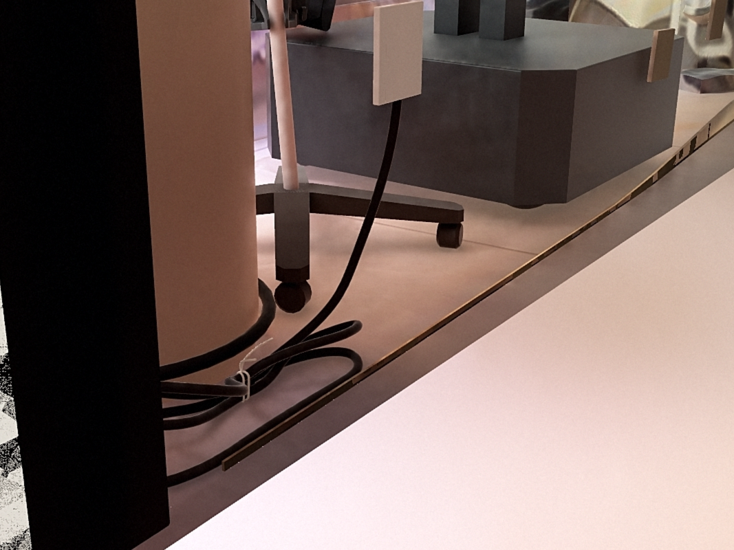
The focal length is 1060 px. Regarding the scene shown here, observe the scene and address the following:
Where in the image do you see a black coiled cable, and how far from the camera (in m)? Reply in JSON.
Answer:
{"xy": [345, 326], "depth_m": 1.204}

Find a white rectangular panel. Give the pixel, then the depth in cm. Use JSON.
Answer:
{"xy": [402, 31], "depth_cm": 107.7}

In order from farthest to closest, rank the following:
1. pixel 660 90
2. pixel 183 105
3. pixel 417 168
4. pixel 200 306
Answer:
1. pixel 660 90
2. pixel 417 168
3. pixel 200 306
4. pixel 183 105

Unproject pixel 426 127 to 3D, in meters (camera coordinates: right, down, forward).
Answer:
(0.096, -0.236, 1.691)

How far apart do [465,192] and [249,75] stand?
636mm

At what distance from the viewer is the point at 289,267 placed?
1.30 meters

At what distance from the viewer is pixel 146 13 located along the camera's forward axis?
3.157 feet

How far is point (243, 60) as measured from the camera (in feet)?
3.58

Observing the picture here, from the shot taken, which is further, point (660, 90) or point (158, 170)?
point (660, 90)

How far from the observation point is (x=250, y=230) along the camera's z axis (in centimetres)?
115.7

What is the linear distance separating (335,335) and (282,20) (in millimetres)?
518

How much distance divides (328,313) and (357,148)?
0.65 m

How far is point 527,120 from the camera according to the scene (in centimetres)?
159.6

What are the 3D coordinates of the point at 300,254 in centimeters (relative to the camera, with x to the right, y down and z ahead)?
(-8.4, -2.5, 133.4)

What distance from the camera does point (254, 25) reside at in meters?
1.49

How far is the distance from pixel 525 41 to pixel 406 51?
0.82 m

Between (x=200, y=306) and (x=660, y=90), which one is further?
(x=660, y=90)

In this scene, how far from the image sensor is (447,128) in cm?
166.9

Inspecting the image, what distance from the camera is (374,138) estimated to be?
5.760 ft
